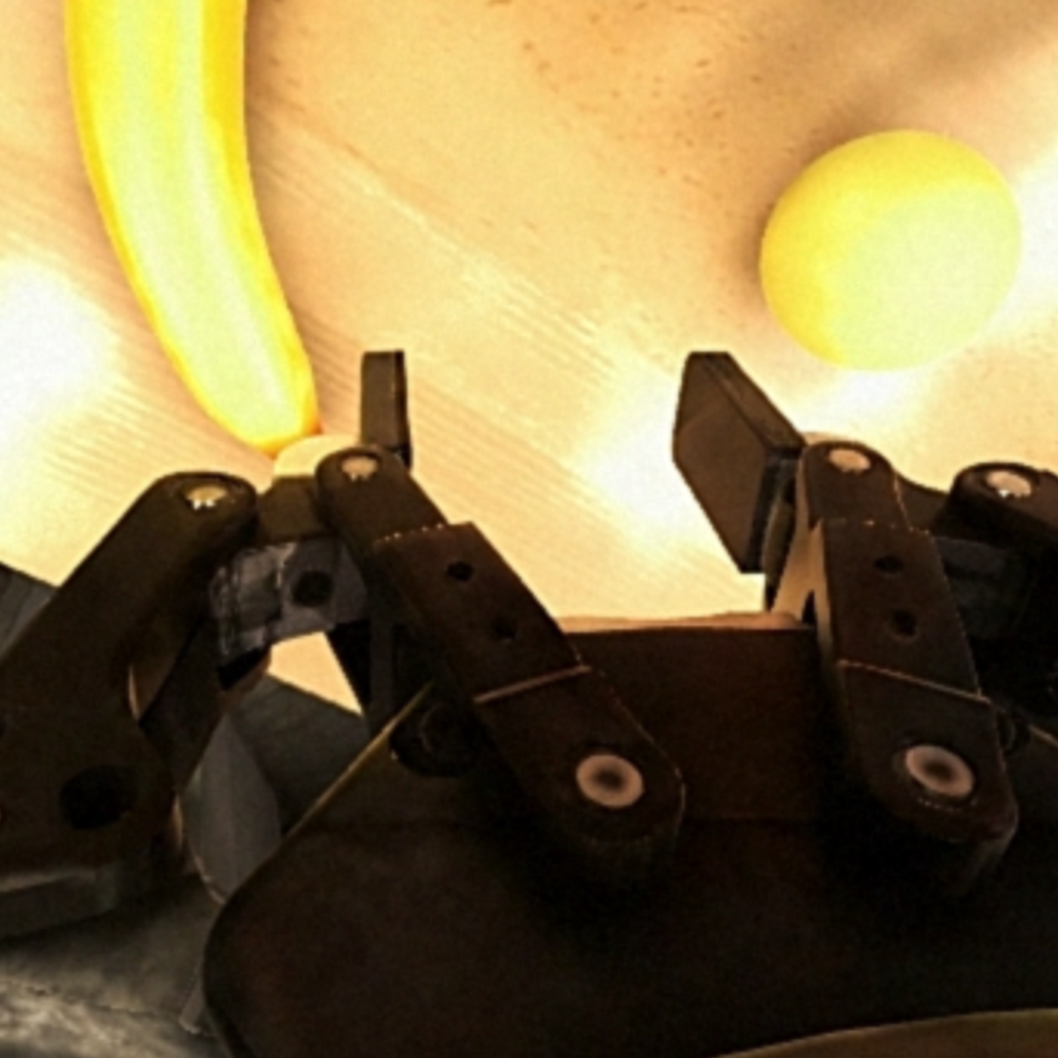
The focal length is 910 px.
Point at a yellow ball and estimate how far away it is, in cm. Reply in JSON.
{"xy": [905, 263], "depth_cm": 20.3}
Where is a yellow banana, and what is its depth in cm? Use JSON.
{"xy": [217, 322], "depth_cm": 21.8}
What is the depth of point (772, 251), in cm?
22.7
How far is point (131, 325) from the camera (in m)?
0.25
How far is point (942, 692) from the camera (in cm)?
7.7
